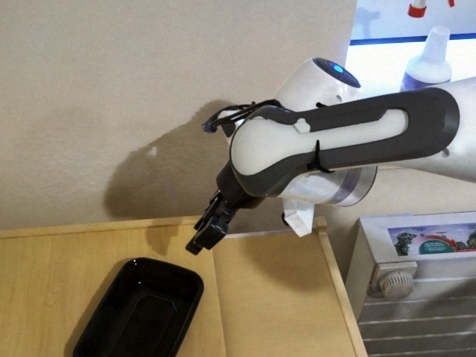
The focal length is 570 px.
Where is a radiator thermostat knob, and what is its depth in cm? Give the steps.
Pixel: (394, 281)
Opposite edges: (382, 289), (412, 279)
Apparent span = sqrt((412 - 382)^2 + (289 - 279)^2) = 32 px
Real span ≈ 6.2 cm
Distance from the camera = focal length * real span / apparent span = 570 * 6.2 / 32 = 110.4 cm
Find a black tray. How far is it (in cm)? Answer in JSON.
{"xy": [137, 333], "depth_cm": 89.0}
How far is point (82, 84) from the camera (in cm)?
96.3
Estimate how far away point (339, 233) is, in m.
1.27
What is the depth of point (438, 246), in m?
1.17
